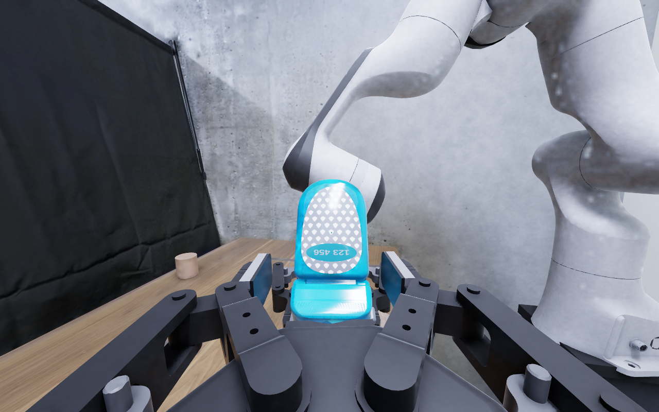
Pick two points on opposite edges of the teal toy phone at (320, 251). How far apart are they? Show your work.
Actual size ≈ 4.9 cm
Endpoints: (295, 251), (368, 251)
Apparent size = 368 − 295 = 73 px
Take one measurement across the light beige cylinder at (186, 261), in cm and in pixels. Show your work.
Actual size ≈ 7.8 cm
Endpoints: (185, 253), (188, 278)
Apparent size = √((188 − 185)² + (278 − 253)²) = 25 px
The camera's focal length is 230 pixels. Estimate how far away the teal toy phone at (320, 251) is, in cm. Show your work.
Depth = focal length × actual size ÷ apparent size = 230 × 4.9 ÷ 73 = 15.4 cm
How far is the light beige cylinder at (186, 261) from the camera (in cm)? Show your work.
Depth = focal length × actual size ÷ apparent size = 230 × 7.8 ÷ 25 = 71.8 cm
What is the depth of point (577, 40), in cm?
34.4
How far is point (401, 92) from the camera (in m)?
0.382
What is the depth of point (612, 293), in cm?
38.4
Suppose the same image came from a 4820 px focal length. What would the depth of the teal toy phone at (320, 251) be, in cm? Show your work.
Depth = focal length × actual size ÷ apparent size = 4820 × 4.9 ÷ 73 = 323.5 cm
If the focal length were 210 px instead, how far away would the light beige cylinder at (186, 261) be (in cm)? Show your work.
Depth = focal length × actual size ÷ apparent size = 210 × 7.8 ÷ 25 = 65.5 cm
